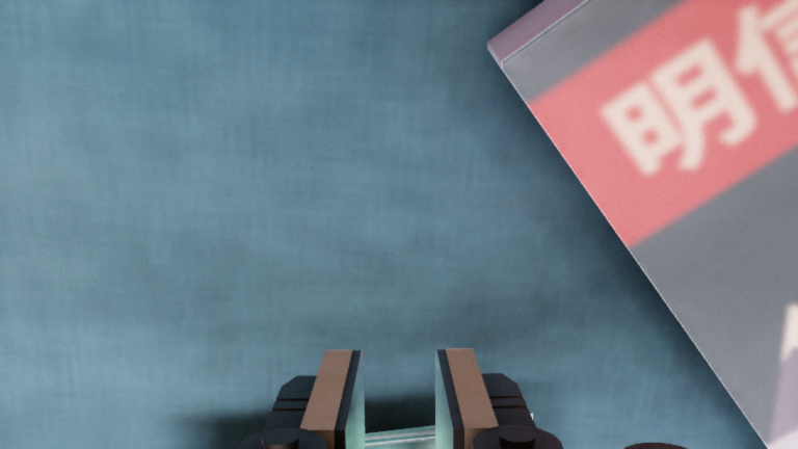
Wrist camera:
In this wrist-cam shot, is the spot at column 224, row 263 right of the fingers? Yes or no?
no
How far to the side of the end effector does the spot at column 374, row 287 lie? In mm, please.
left: 6 mm
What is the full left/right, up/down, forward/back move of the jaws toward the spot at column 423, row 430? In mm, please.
right: 6 mm, down: 21 mm, forward: 38 mm
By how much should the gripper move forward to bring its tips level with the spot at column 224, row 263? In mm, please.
about 46 mm
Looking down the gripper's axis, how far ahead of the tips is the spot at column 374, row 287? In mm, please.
about 49 mm
